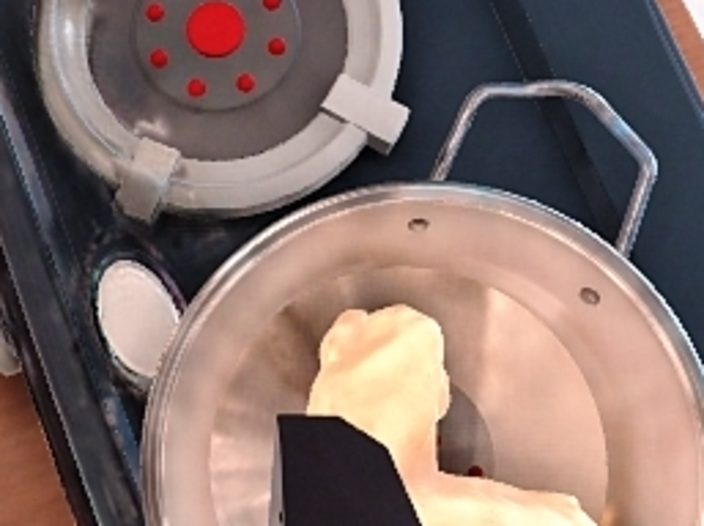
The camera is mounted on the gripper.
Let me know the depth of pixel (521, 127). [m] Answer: Estimated at 0.198 metres.
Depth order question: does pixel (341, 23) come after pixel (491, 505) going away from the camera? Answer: yes
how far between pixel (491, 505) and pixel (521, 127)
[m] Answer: Looks like 0.089 metres.
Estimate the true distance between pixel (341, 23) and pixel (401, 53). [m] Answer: Best guess: 0.015 metres.
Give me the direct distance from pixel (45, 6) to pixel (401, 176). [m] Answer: About 0.087 metres.
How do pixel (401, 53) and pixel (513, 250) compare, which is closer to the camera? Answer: Pretty sure it's pixel (513, 250).
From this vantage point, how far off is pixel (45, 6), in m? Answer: That's 0.182 metres.
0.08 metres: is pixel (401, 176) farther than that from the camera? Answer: yes
